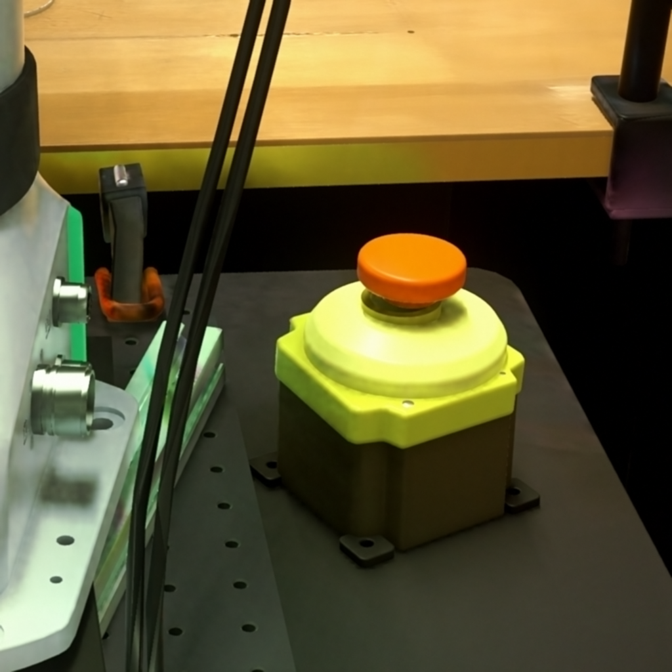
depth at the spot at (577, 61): 1.219m
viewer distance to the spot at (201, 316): 0.673m
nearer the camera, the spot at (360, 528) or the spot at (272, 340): the spot at (360, 528)
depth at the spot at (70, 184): 1.095m
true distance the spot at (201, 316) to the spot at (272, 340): 0.277m
